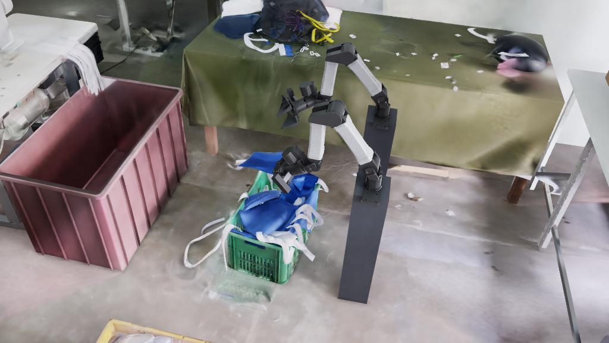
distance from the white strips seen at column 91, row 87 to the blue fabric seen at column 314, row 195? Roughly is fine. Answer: approx. 1.3 m
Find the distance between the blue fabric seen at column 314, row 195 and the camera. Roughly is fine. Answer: approx. 2.6 m
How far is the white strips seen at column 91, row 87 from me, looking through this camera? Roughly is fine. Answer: approx. 2.8 m
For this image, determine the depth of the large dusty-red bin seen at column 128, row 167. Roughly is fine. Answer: approx. 2.4 m
